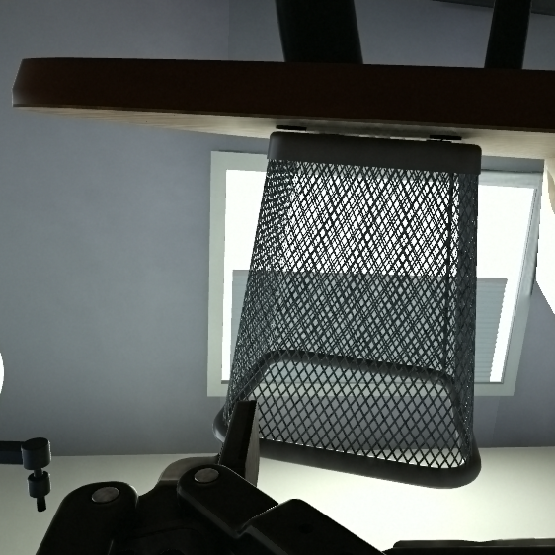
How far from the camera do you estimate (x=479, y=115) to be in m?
0.143

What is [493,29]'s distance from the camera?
446 mm

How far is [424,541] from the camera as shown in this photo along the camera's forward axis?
91mm

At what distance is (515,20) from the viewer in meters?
0.435

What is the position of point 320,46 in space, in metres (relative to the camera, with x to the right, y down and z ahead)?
(0.017, -0.089, 0.214)

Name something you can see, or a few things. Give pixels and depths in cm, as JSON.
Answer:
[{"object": "gray bin", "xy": [426, 150], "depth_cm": 16.6}]

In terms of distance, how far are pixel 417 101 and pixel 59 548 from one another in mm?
132

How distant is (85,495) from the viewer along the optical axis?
4.04 inches

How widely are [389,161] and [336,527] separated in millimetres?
117

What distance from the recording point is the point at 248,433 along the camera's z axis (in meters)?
0.130

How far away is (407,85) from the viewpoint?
0.149 m

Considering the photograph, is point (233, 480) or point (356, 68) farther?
point (356, 68)

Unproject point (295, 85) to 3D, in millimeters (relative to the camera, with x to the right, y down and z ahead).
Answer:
(6, -55, 158)

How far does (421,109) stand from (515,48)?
35.6 centimetres

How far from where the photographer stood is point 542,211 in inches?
17.38

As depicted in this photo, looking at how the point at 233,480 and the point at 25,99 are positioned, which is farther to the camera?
the point at 25,99

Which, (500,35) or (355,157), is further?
(500,35)

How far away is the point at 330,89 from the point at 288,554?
122 mm
